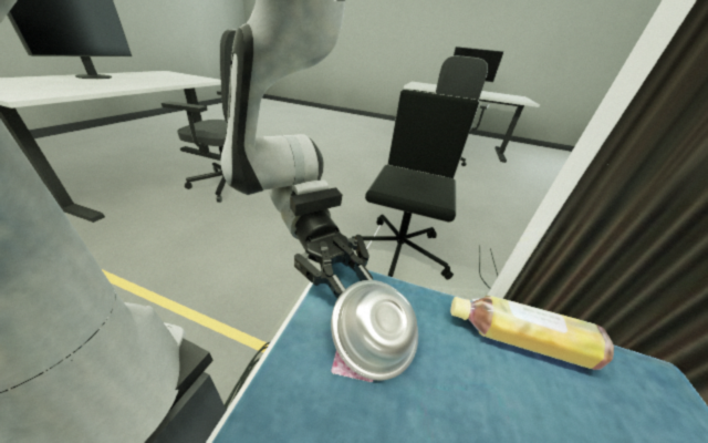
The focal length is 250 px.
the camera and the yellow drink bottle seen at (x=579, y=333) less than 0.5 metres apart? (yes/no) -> yes
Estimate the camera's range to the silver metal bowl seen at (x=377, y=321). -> 0.331 metres
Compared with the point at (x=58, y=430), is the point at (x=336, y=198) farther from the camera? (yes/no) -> yes
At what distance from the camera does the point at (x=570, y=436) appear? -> 0.303 metres
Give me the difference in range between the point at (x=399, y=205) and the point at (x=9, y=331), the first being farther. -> 1.112 metres
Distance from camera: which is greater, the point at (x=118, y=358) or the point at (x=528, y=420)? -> the point at (x=528, y=420)
